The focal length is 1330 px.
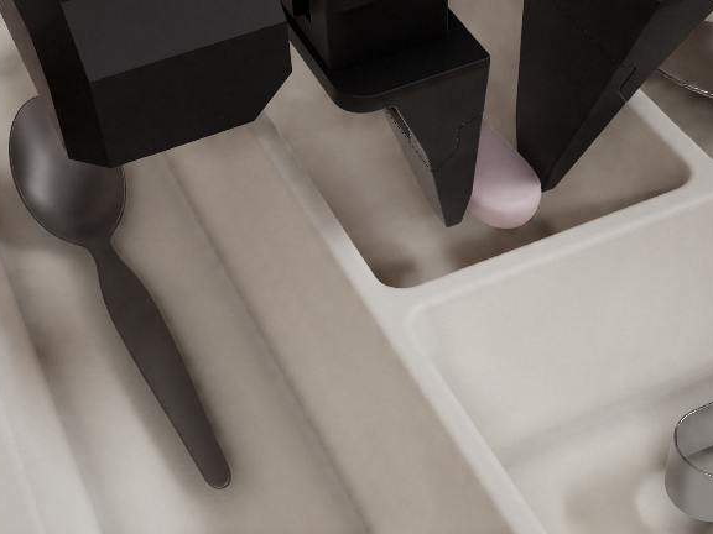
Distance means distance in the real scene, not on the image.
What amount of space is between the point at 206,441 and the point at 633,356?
0.099 meters

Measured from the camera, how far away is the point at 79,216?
362 millimetres

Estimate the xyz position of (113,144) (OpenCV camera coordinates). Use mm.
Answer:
(-40, -20, 218)

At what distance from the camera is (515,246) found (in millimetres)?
348

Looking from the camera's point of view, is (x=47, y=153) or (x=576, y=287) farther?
(x=47, y=153)

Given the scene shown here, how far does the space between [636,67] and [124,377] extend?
5.61 inches

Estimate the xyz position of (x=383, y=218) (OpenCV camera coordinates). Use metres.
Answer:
(0.007, -0.013, 0.359)

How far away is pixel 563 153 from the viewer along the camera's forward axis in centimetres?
29.9

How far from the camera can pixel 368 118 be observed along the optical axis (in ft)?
1.278

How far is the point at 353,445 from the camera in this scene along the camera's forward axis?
0.950 feet

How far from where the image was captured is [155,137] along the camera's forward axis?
0.724 feet

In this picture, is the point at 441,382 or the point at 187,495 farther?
the point at 187,495

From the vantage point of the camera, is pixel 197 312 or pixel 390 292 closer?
pixel 390 292

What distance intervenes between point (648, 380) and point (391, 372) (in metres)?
0.074

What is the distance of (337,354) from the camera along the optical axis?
290 mm

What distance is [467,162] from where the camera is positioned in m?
0.279

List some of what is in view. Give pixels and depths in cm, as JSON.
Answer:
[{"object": "small spoon", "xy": [69, 213], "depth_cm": 36.2}]
